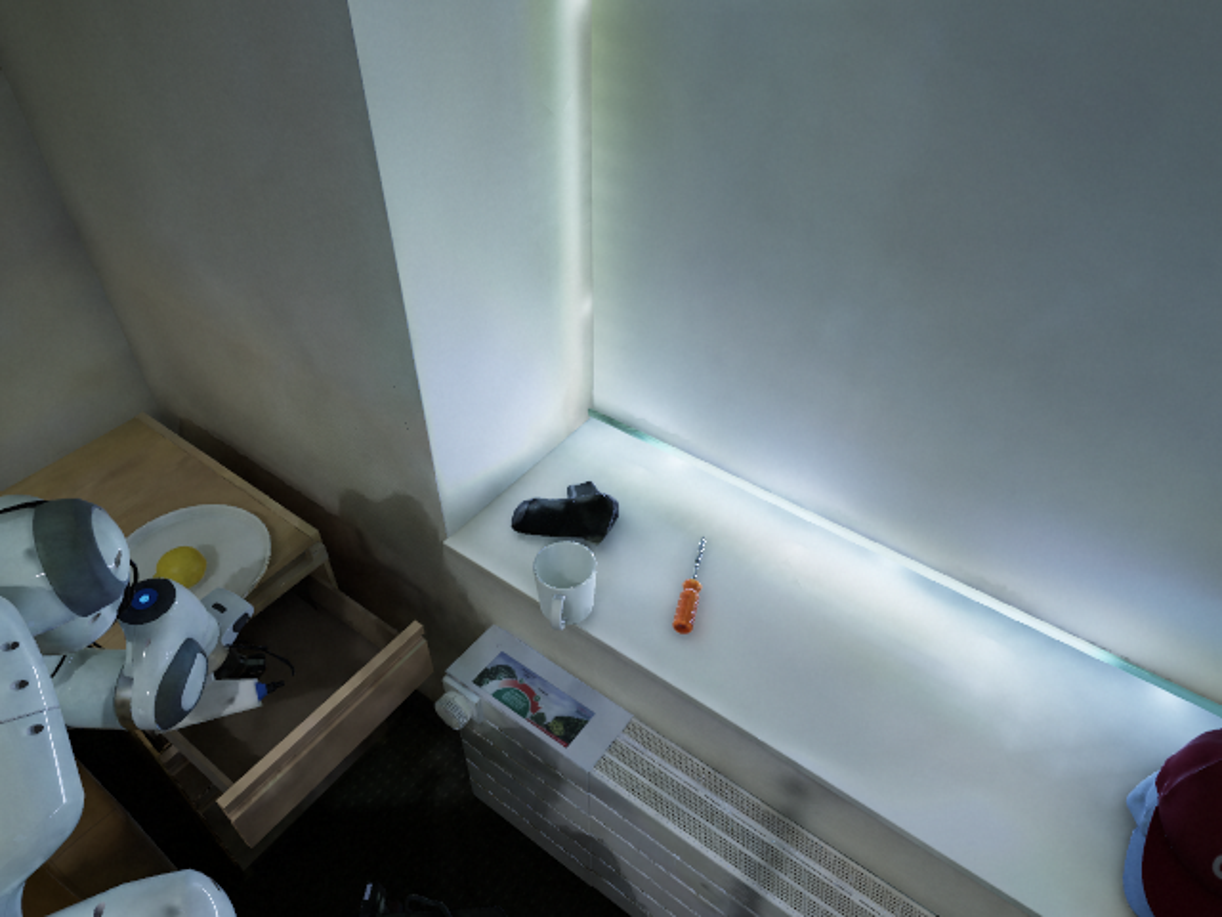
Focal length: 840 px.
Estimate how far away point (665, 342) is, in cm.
136.7
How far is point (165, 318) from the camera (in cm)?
161.4
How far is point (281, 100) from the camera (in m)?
1.015
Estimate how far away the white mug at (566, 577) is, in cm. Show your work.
Actual size ≈ 12.0 cm
Edges: (559, 542), (575, 622)
Size in pixels = √((575 - 559)² + (622 - 542)²) = 82 px
Depth = focal length · actual size / size in pixels = 840 · 12.0 / 82 = 122.9 cm
